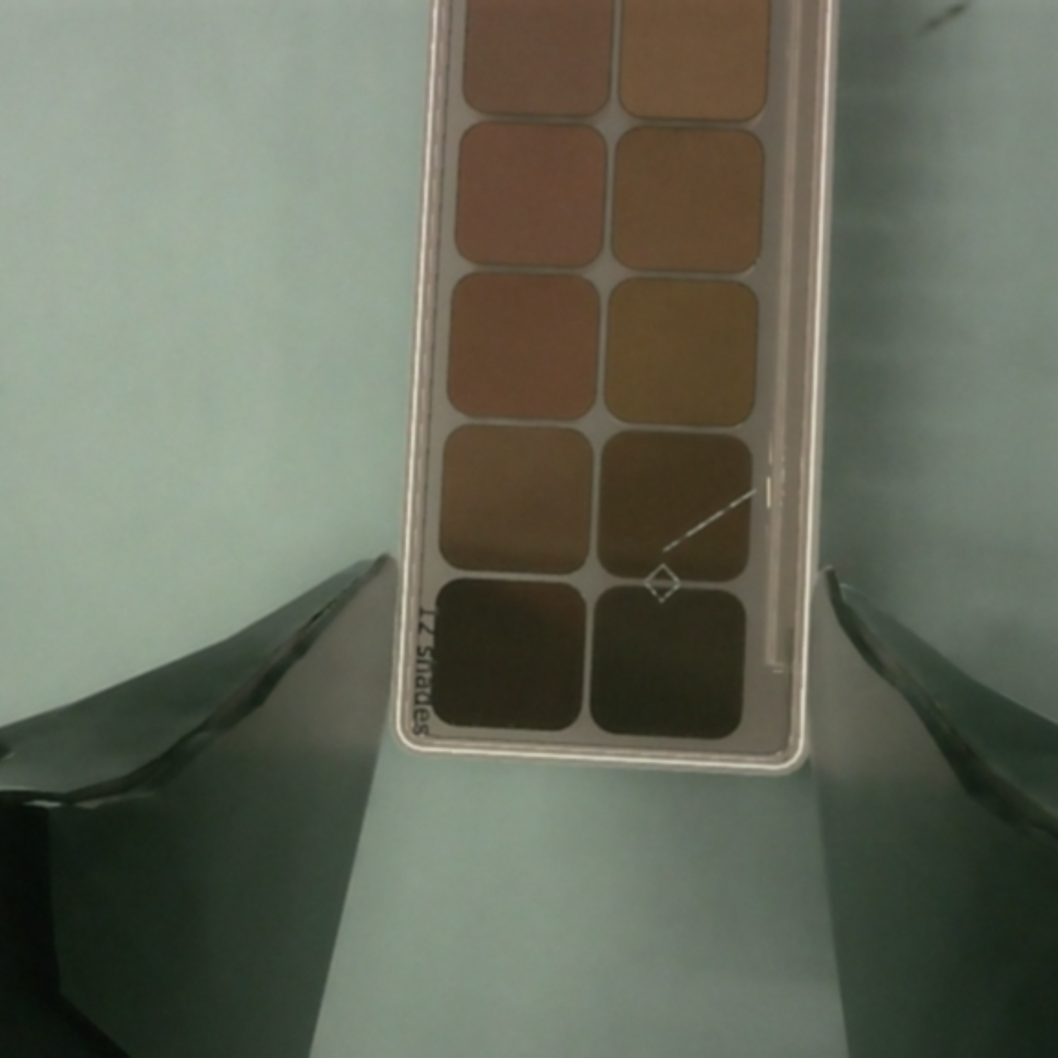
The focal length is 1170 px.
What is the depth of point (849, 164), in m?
0.181
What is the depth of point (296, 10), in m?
0.182
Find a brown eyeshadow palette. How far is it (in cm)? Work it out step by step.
Position in the image: (542, 574)
Edges: (409, 369), (824, 389)
Size in pixels = sqrt((824 - 409)^2 + (389 - 369)^2) = 415 px
Physical size: about 5.2 cm
Distance = focal length * physical size / size in pixels = 1170 * 5.2 / 415 = 14.7 cm
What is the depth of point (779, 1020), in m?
0.173
